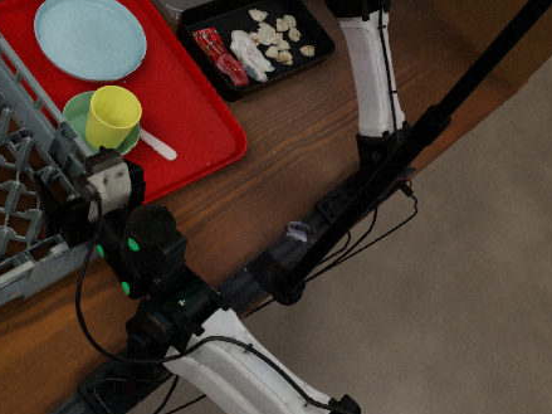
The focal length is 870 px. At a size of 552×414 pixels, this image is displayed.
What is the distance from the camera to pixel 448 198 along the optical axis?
269.8 centimetres

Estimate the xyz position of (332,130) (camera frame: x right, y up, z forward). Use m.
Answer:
(0.103, 0.140, 1.583)

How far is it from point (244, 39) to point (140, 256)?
0.67 metres

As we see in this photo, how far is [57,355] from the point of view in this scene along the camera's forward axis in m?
1.18

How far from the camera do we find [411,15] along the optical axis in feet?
6.01

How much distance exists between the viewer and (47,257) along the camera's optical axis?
1.13 m

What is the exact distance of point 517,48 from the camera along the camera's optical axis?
179.9cm

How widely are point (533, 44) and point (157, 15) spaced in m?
0.78

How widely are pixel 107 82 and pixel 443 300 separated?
54.77 inches

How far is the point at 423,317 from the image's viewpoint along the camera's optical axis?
2438mm

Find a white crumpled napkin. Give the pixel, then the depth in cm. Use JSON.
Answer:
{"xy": [255, 68], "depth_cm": 155.7}

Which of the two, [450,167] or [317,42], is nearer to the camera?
[317,42]

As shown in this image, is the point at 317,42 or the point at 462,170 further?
the point at 462,170

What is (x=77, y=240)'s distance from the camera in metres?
1.10

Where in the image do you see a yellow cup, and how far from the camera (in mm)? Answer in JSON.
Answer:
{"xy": [107, 121], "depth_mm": 1378}

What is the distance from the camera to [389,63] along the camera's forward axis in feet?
4.43

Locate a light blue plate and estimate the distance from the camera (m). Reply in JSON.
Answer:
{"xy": [73, 20], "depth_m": 1.456}

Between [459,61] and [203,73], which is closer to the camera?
[203,73]

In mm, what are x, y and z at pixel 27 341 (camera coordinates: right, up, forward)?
(-334, -180, 1177)

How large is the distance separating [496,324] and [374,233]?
44.4cm
